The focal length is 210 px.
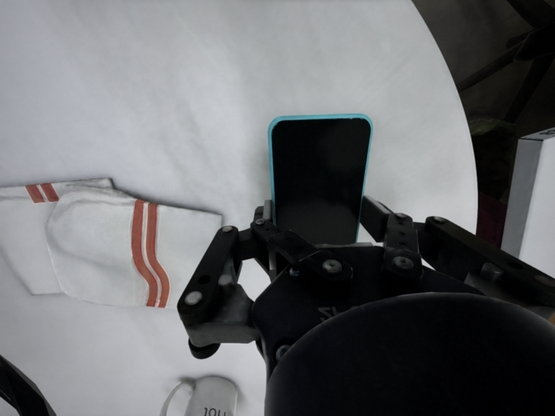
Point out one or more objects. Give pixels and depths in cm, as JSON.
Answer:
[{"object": "desk chair", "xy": [526, 48], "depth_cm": 44.2}, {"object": "white mug", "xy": [220, 395], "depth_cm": 34.3}]

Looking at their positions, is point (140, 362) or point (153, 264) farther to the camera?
point (140, 362)

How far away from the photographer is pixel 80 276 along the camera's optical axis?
22.4 centimetres

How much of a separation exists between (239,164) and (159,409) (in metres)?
0.520

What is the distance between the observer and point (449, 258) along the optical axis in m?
0.105

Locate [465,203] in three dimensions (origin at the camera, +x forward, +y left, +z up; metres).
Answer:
(0.243, -0.223, 0.005)

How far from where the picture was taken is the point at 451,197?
24.0 centimetres

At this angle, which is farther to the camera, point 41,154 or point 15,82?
point 41,154

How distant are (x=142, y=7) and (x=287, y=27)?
119 millimetres

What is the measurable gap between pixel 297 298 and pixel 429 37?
0.244 m

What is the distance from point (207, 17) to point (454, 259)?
0.244 m

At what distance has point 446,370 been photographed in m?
0.029

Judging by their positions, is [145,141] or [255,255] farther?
[145,141]

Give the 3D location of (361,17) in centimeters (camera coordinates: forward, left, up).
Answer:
(17.3, -7.1, 16.0)

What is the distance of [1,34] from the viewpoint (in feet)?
0.565

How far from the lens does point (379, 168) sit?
0.224 metres

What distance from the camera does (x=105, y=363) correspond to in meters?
0.347

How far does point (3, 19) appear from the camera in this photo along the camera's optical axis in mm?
169
